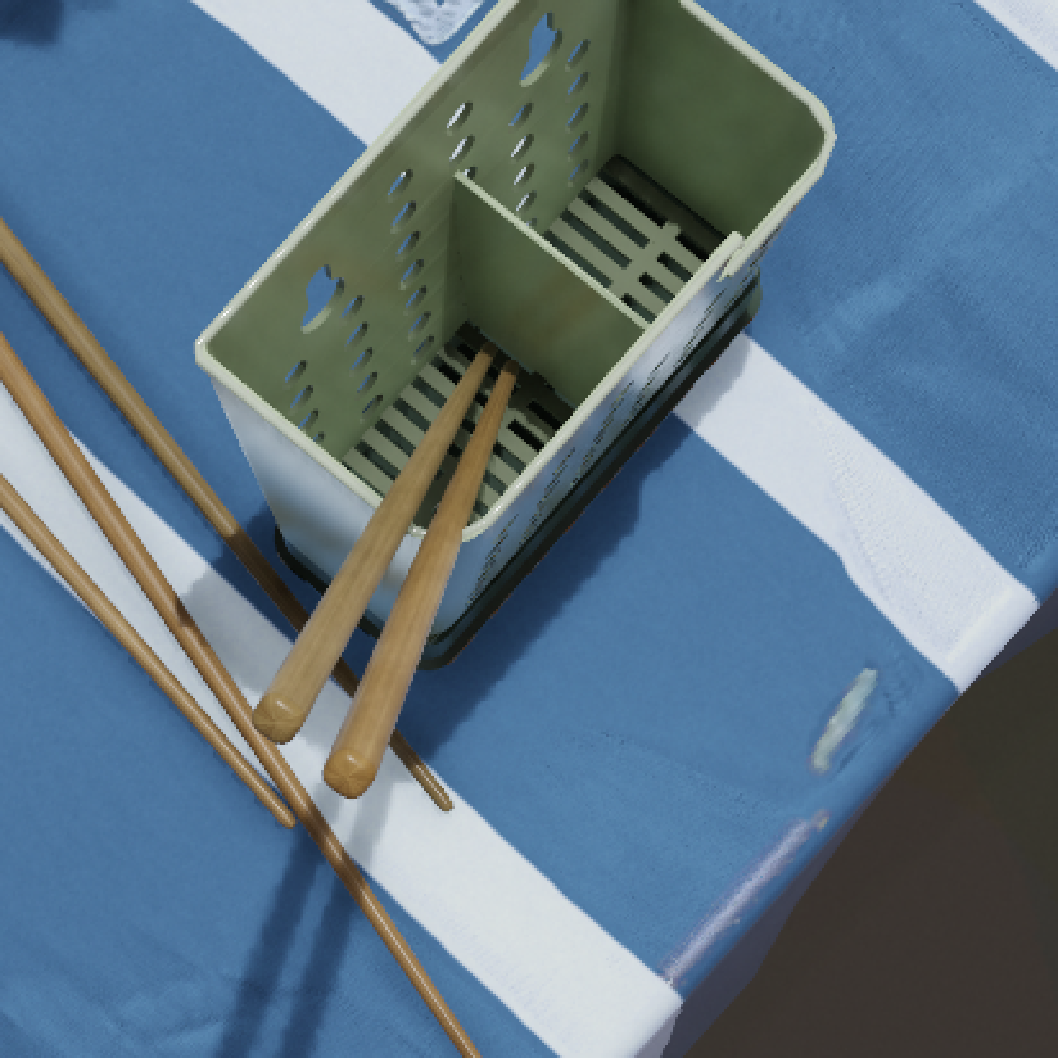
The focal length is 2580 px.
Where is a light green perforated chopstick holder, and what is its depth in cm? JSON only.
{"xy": [692, 98], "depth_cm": 58.7}
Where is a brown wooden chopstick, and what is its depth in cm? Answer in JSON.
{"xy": [229, 532], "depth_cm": 63.8}
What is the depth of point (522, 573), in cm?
63.7
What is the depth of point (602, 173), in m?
0.646
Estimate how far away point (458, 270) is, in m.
0.601
